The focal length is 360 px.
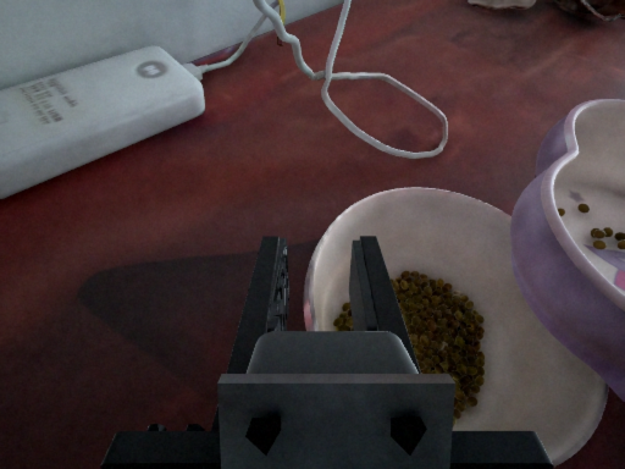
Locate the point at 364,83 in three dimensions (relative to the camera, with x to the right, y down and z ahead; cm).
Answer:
(4.7, -13.8, 32.5)

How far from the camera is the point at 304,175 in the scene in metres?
0.252

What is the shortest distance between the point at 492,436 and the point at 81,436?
0.535 feet

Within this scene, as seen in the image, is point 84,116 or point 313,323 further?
point 84,116

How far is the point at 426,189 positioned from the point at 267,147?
13.2cm

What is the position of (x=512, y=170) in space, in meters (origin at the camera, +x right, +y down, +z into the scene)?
(0.159, -0.051, 0.284)

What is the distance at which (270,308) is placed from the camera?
0.107 meters

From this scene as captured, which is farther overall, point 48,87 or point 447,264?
point 48,87

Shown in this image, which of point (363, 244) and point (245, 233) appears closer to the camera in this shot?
point (363, 244)

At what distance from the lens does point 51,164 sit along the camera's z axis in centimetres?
21.4

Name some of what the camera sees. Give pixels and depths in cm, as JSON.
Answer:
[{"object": "white rectangular block", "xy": [134, 88], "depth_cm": 24.1}, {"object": "white charging cable", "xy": [292, 40], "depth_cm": 16.7}]

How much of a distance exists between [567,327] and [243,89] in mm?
276

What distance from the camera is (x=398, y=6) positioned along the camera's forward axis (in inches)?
16.70

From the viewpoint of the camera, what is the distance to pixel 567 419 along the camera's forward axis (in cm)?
13.2

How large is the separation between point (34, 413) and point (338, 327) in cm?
13.8

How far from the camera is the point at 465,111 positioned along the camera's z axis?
1.053 feet

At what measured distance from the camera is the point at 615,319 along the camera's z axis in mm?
93

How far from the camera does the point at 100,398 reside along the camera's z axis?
16.0 cm
